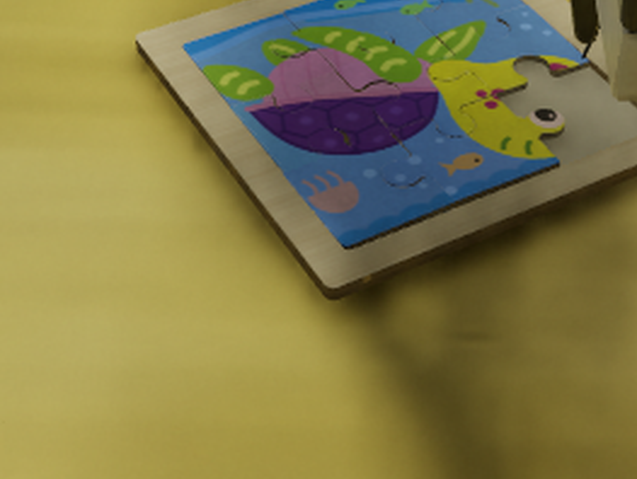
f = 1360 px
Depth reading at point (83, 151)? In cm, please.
33.7

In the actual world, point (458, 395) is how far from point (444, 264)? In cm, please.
3.8

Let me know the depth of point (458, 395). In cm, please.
27.8

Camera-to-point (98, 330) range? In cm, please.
29.4

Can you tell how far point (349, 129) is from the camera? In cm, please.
33.3

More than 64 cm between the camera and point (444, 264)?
Nope

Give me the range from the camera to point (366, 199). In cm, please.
31.4

